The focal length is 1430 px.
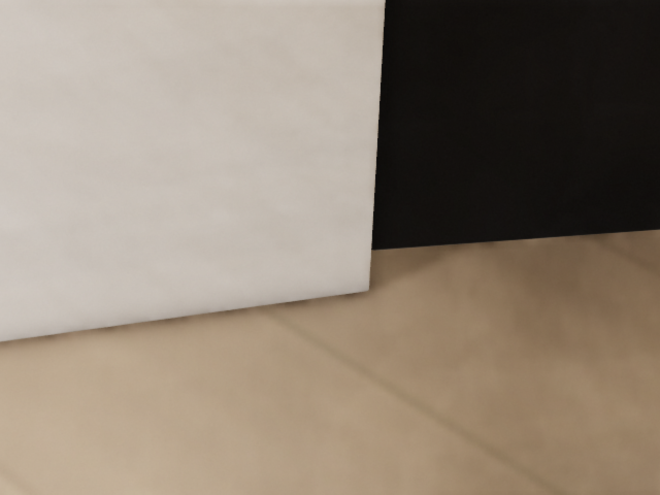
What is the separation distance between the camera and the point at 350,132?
794 millimetres

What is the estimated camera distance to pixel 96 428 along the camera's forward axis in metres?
0.820

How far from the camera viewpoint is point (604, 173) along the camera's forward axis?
35.09 inches

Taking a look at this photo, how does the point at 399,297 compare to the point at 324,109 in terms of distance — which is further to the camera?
the point at 399,297

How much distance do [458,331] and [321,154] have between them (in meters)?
0.152

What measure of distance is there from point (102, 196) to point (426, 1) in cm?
20.8

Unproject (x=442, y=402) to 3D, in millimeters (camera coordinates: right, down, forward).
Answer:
(66, 91, 837)

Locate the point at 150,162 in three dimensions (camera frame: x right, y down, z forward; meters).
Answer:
(-0.098, -0.046, 0.781)

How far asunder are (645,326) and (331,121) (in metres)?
0.246

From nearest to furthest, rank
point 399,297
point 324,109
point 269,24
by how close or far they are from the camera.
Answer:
point 269,24 < point 324,109 < point 399,297

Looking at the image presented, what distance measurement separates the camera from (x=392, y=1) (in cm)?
77.6

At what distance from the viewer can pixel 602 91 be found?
84.1cm

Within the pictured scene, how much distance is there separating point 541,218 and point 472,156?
0.077m

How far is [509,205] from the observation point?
90.2 cm

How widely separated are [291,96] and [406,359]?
0.187 metres

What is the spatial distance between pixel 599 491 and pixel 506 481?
52mm

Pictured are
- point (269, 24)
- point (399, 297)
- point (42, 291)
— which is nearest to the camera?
point (269, 24)

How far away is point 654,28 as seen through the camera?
81.1 cm

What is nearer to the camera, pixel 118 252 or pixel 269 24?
pixel 269 24

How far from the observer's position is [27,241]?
80.6cm

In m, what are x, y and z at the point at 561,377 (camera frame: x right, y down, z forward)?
(0.138, 0.078, 0.851)

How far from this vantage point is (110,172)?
781mm
